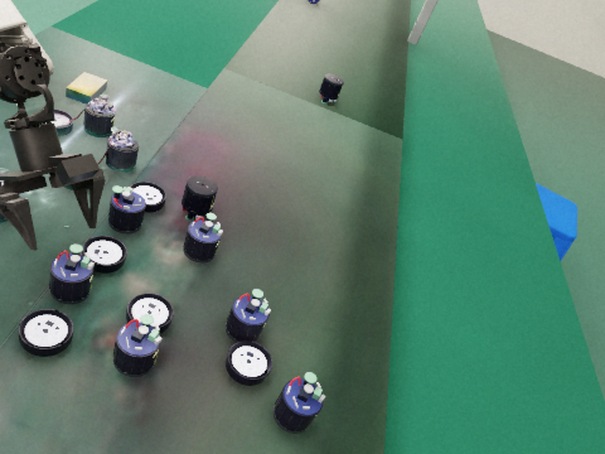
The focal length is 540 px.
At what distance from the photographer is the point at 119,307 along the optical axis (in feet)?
2.570

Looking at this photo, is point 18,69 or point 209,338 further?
point 209,338

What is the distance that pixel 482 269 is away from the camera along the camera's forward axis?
117.9 centimetres

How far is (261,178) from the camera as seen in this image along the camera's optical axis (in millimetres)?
1160

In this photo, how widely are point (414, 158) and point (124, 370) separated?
101.0 centimetres

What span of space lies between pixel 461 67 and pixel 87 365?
195.3cm

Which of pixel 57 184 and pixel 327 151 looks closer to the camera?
pixel 57 184

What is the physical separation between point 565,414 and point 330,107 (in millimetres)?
964

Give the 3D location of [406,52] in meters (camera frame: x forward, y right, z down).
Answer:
(2.135, 0.396, -0.667)

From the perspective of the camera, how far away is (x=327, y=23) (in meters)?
2.085

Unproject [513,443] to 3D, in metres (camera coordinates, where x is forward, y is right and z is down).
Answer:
(0.842, 0.327, 0.335)

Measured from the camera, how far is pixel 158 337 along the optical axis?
27.43 inches

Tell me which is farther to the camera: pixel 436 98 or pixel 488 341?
pixel 436 98

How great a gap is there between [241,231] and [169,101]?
448 mm

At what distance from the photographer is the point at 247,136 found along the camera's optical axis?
127.1cm

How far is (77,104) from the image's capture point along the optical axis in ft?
3.738

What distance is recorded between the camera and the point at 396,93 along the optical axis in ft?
5.833
